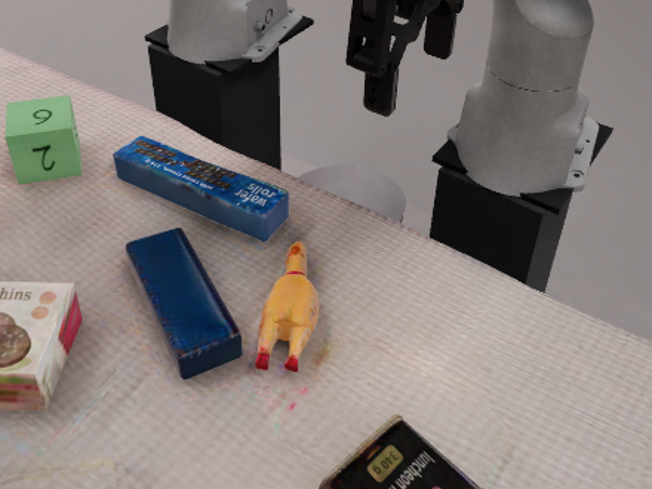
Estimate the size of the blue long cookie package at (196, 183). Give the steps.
Actual size ≈ 21.3 cm
Edges: (117, 151), (285, 220)
Apparent size = sqrt((285 - 117)^2 + (220 - 151)^2) = 182 px
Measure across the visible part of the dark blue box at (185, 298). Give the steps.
Actual size ≈ 6.3 cm
Edges: (151, 314), (214, 286)
Apparent size = sqrt((214 - 151)^2 + (314 - 286)^2) = 69 px
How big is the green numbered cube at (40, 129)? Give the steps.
Actual size ≈ 9.5 cm
Edges: (36, 99), (48, 179)
Apparent size = sqrt((48 - 36)^2 + (179 - 99)^2) = 81 px
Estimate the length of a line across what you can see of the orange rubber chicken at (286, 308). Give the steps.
Actual size ≈ 5.1 cm
Edges: (266, 300), (316, 320)
Apparent size = sqrt((316 - 266)^2 + (320 - 300)^2) = 54 px
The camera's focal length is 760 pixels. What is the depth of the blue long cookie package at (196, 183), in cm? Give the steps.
Distance from the camera = focal length * actual size / apparent size = 760 * 21.3 / 182 = 88.9 cm
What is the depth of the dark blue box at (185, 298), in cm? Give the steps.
Distance from the camera = focal length * actual size / apparent size = 760 * 6.3 / 69 = 69.4 cm
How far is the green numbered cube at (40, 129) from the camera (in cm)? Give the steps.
Distance from the camera = focal length * actual size / apparent size = 760 * 9.5 / 81 = 89.1 cm
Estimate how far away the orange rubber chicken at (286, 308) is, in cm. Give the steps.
Distance from the camera = focal length * actual size / apparent size = 760 * 5.1 / 54 = 71.8 cm
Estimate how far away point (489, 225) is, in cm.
94.5
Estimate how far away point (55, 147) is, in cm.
85.9
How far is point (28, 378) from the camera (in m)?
0.618
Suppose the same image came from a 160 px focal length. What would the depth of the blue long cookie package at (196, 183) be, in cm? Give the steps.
Distance from the camera = focal length * actual size / apparent size = 160 * 21.3 / 182 = 18.7 cm
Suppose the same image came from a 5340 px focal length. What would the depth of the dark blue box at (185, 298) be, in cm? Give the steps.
Distance from the camera = focal length * actual size / apparent size = 5340 * 6.3 / 69 = 487.6 cm
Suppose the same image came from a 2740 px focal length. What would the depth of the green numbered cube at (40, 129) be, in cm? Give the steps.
Distance from the camera = focal length * actual size / apparent size = 2740 * 9.5 / 81 = 321.4 cm
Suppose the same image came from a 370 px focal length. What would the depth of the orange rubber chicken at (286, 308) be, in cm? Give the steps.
Distance from the camera = focal length * actual size / apparent size = 370 * 5.1 / 54 = 34.9 cm
